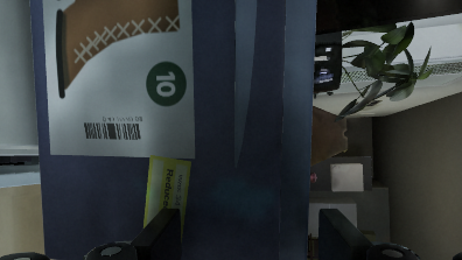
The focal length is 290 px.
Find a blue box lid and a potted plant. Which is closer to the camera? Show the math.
Blue box lid: at (299, 116), depth ≈ 11.7 cm
Potted plant: at (333, 76), depth ≈ 81.3 cm
Comparison: 11.7 < 81.3
Answer: blue box lid
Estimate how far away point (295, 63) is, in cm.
11.5
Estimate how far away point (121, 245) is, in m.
0.07
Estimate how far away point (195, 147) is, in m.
0.12
